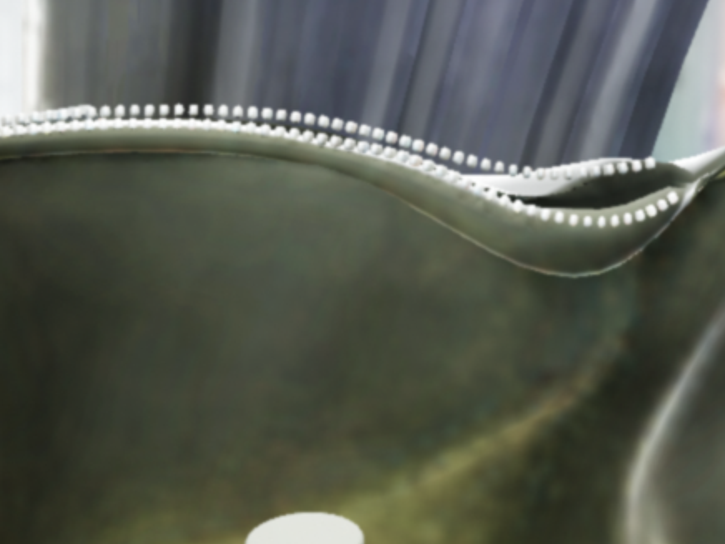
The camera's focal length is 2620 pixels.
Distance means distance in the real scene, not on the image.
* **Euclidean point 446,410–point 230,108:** 100.9 centimetres
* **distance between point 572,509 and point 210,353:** 8.5 centimetres
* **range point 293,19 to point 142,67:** 9.1 centimetres
